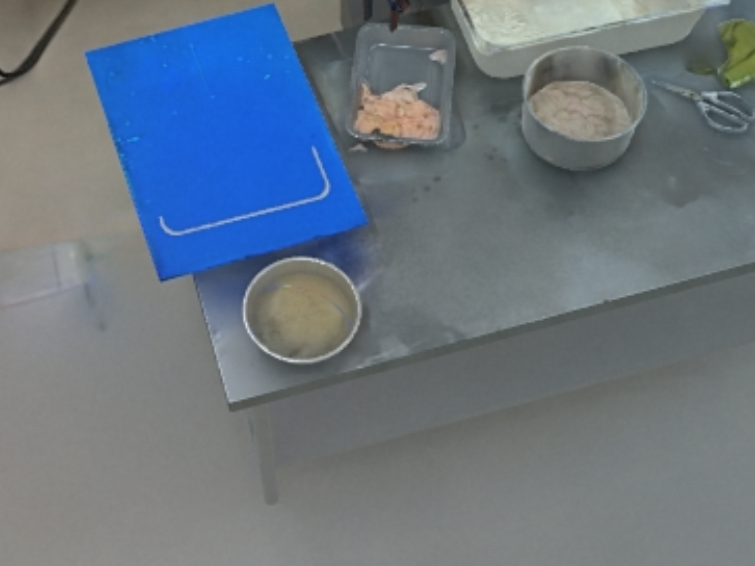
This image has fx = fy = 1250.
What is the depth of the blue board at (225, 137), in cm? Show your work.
True size ≈ 41.8 cm
Edge pixels: (122, 171), (318, 108)
Size in pixels = √((318 - 122)² + (171 - 108)²) = 206 px
Distance from the camera = focal length × true size / size in pixels = 1250 × 41.8 / 206 = 253.6 cm
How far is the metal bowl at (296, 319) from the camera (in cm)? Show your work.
True size ≈ 20.7 cm
Edge pixels: (262, 349), (340, 270)
Size in pixels = √((340 - 262)² + (349 - 270)²) = 111 px
Distance from the camera = focal length × true size / size in pixels = 1250 × 20.7 / 111 = 233.1 cm
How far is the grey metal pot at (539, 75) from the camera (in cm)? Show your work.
True size ≈ 25.8 cm
Edge pixels: (584, 45), (584, 170)
Size in pixels = 170 - 45 = 125 px
Distance from the camera = focal length × true size / size in pixels = 1250 × 25.8 / 125 = 258.0 cm
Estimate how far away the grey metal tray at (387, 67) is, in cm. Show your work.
True size ≈ 21.1 cm
Edge pixels: (351, 79), (453, 89)
Size in pixels = √((453 - 351)² + (89 - 79)²) = 102 px
Distance from the camera = focal length × true size / size in pixels = 1250 × 21.1 / 102 = 258.6 cm
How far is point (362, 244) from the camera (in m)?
2.445
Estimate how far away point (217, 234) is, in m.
2.375
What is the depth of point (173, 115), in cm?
255.5
